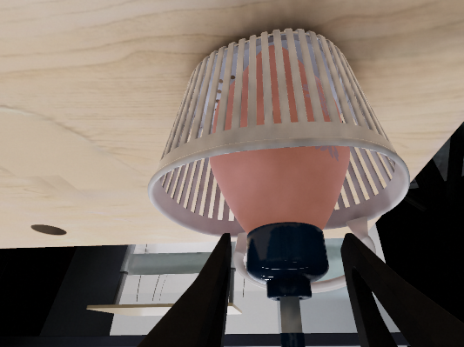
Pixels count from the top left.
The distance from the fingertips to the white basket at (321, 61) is 95 mm.
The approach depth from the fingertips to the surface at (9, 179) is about 148 mm.
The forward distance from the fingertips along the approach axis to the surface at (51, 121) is 119 mm.
